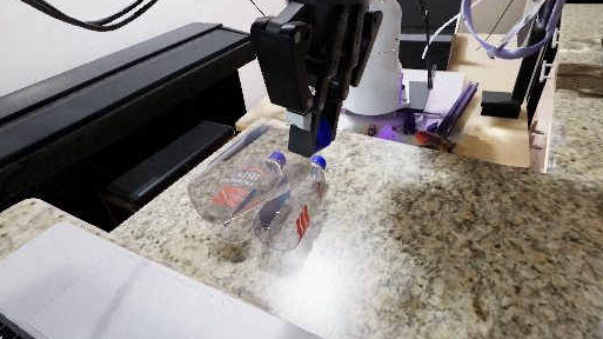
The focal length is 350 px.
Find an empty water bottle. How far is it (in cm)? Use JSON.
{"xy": [272, 172], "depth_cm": 29.0}
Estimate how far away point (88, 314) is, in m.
0.263
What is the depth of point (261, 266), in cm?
45.5
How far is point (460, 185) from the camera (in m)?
0.539
